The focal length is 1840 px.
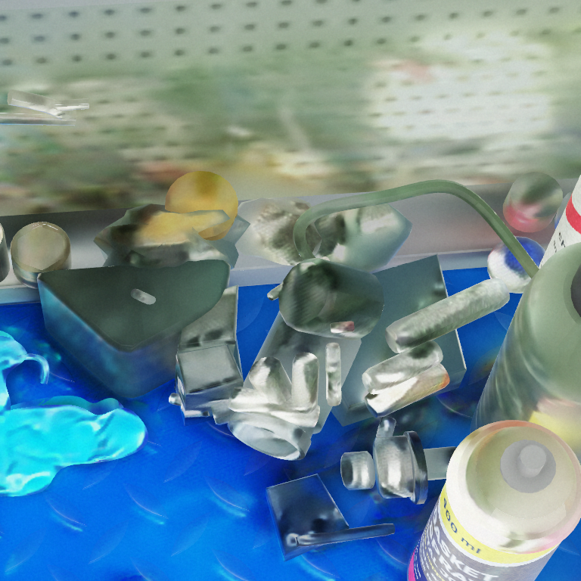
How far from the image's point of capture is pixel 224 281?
1.001 meters

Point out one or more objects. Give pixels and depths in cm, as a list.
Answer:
- yellow cap [193,195]: 101.8 cm
- blue rubber glove [63,433]: 103.7 cm
- dark container [94,320]: 98.5 cm

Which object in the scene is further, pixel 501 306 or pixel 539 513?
pixel 501 306

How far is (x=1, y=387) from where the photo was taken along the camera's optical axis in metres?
1.041

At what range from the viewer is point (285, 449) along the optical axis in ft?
3.381

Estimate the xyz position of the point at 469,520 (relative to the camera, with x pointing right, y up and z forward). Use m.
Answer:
(0.084, -0.108, 0.865)

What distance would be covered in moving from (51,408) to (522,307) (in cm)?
29.4

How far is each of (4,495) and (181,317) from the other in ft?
0.474

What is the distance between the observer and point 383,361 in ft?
3.315

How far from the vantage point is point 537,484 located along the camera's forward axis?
84.7cm

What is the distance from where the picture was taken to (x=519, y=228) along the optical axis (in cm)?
107.6

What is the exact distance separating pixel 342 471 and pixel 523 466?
7.76 inches

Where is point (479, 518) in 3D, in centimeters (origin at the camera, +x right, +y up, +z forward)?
(8.8, -10.7, 86.2)

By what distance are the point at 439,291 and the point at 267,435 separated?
0.415ft

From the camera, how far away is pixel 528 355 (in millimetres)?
893

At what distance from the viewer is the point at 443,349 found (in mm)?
1042

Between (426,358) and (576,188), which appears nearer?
(576,188)

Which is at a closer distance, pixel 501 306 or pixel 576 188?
pixel 576 188
